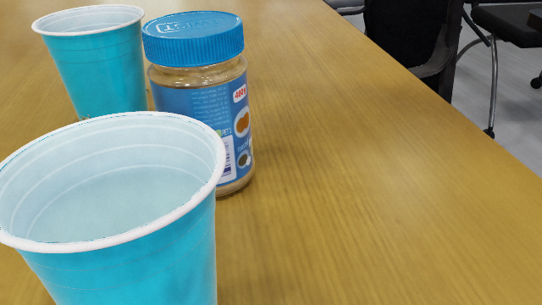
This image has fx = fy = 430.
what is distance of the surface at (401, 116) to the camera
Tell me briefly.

Close to 45.5 cm.

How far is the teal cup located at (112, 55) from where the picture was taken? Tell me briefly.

Close to 37.0 cm.

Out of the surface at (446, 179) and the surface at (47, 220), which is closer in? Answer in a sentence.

The surface at (47, 220) is closest.

